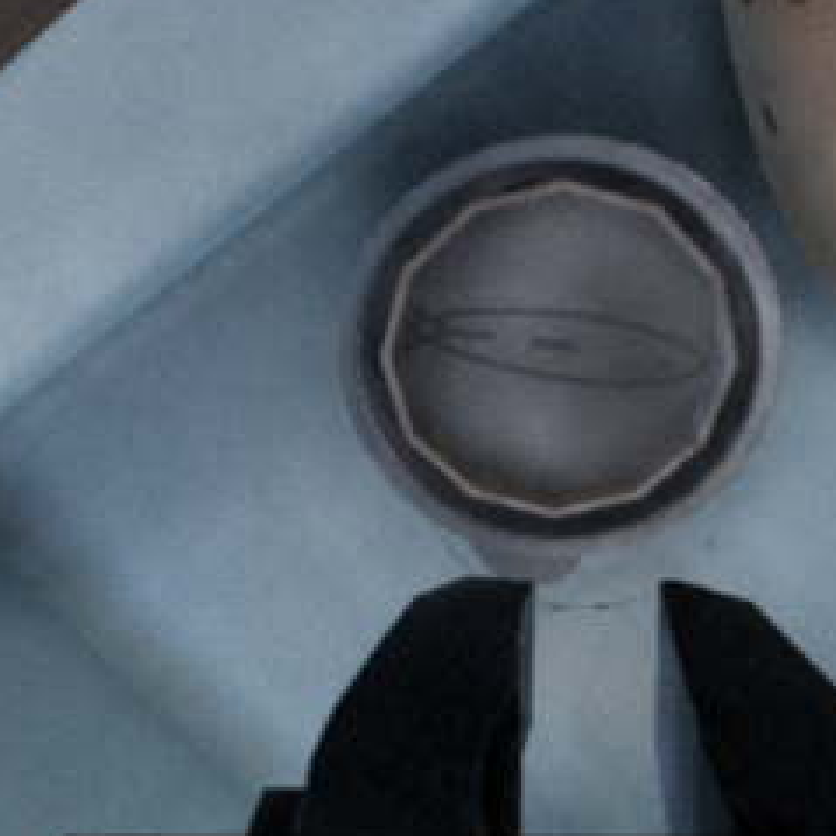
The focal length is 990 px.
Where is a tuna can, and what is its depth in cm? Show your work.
Location: (718, 376)
Opposite edges: (437, 227), (678, 468)
Apparent size = √((678 − 437)² + (468 − 227)²) = 341 px
True size ≈ 5.3 cm
Depth = focal length × true size ÷ apparent size = 990 × 5.3 ÷ 341 = 15.4 cm
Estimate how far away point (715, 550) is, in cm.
19.5
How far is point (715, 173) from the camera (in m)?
0.169
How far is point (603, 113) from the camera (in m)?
0.165
